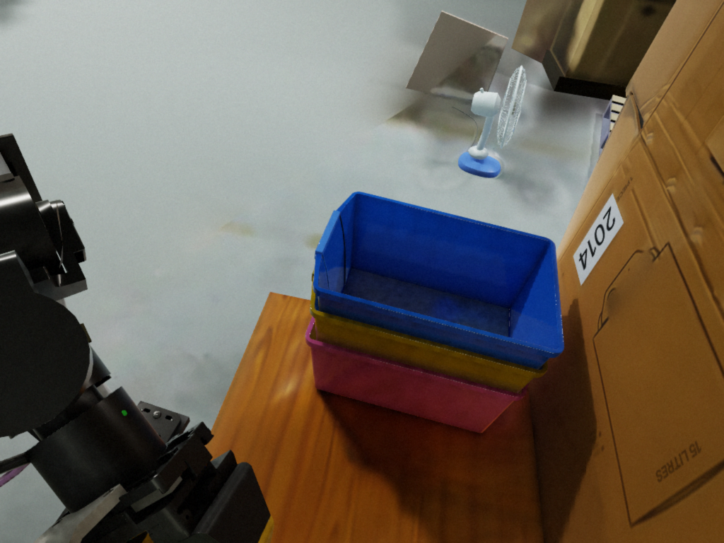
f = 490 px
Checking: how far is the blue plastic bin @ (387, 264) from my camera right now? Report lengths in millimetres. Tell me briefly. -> 824 millimetres or so.
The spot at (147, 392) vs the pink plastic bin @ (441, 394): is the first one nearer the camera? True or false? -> False
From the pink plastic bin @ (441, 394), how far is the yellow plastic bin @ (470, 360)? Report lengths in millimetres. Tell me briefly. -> Approximately 100 millimetres.
